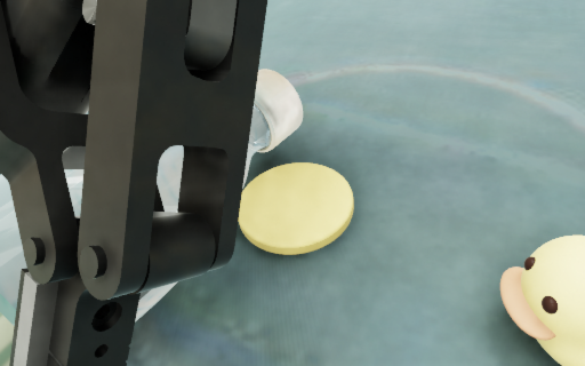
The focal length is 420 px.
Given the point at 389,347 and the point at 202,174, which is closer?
the point at 202,174

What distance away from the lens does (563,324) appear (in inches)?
4.17

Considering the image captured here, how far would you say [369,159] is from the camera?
197 mm

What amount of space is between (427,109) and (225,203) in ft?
0.561

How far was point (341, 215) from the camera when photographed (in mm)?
165

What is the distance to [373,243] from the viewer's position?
0.161 m

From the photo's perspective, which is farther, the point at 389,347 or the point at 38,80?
the point at 389,347

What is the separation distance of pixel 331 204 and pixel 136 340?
0.087 meters

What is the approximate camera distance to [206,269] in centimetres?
7.7

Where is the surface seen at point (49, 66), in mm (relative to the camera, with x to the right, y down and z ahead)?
(-48, -23, 84)

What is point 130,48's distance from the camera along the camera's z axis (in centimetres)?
5.8

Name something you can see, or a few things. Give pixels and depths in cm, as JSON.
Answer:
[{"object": "flat yellow disc", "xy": [295, 227], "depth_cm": 16.4}]

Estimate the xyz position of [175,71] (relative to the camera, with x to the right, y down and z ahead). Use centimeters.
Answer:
(-1.7, -1.6, 6.2)

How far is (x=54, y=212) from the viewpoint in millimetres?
74

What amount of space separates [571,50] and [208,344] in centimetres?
25.0

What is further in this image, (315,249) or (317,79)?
(317,79)

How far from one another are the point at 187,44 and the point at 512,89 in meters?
0.208

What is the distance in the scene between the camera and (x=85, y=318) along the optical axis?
3.18 inches
